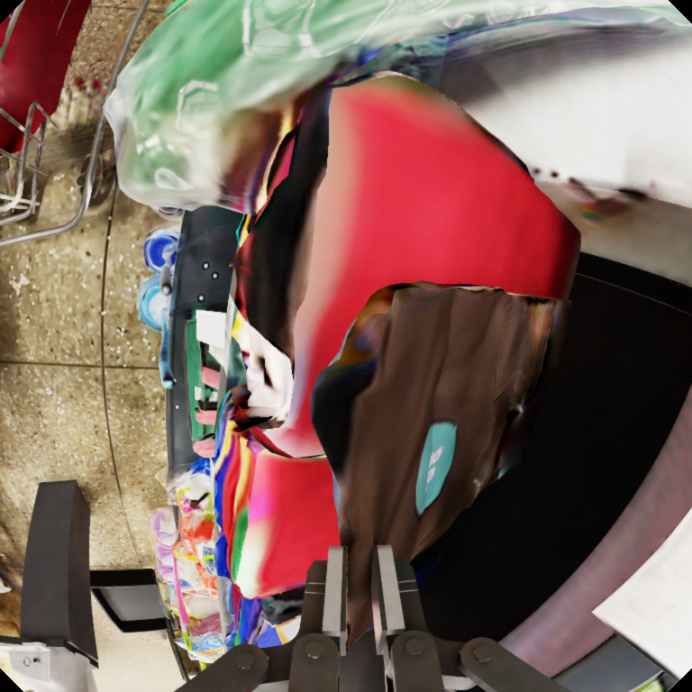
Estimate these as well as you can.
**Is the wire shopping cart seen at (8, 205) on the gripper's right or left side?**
left

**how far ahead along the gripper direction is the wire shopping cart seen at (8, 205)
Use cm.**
about 7.7 centimetres

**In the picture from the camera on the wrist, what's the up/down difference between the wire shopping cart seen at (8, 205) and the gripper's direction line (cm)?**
17.0 centimetres up

